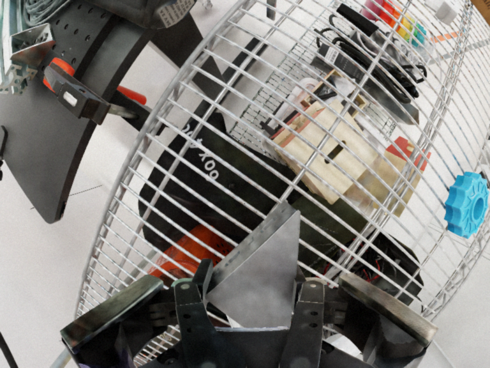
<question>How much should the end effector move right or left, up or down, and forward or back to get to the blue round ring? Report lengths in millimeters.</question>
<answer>right 271 millimeters, up 12 millimeters and forward 16 millimeters</answer>
